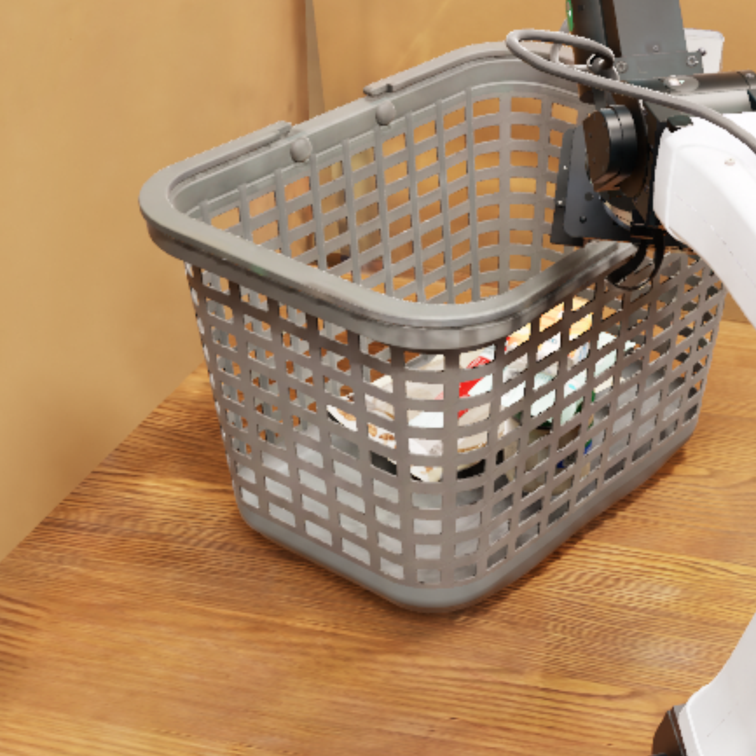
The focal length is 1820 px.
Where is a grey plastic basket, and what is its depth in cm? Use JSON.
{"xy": [468, 559], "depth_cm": 124.0}
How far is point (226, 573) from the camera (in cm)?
132.2
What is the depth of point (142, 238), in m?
1.429
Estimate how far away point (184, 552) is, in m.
1.341
